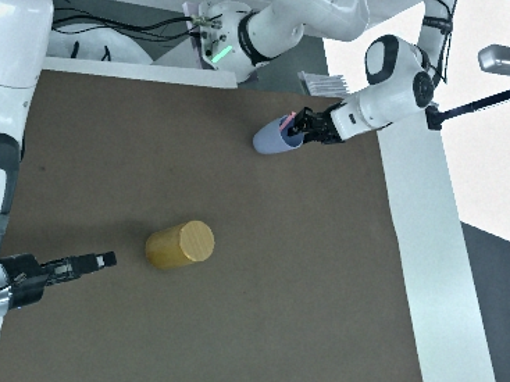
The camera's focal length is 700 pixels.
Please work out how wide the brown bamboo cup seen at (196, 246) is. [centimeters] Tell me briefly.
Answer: Looks like 8 centimetres.
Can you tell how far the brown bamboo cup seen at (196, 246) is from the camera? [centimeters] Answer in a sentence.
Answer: It's 134 centimetres away.
